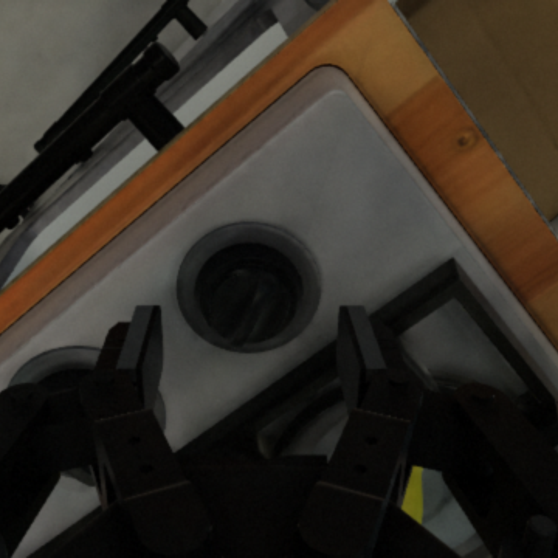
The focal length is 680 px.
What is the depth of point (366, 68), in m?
0.217
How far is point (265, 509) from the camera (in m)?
0.128
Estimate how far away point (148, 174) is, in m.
0.231
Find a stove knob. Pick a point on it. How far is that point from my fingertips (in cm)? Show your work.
Where the fingertips would meet: pixel (250, 337), depth ≈ 20.6 cm
Stove knob: pixel (228, 284), depth ≈ 21.8 cm
Ahead = object depth − fingertip depth = 21.8 − 20.6 = 1.2 cm
Right of the fingertips ≈ -0.7 cm
Down from the fingertips ≈ -1.6 cm
Straight-line distance = √(ahead² + right² + down²) = √(1.2² + (-0.7)² + (-1.6)²) = 2.1 cm
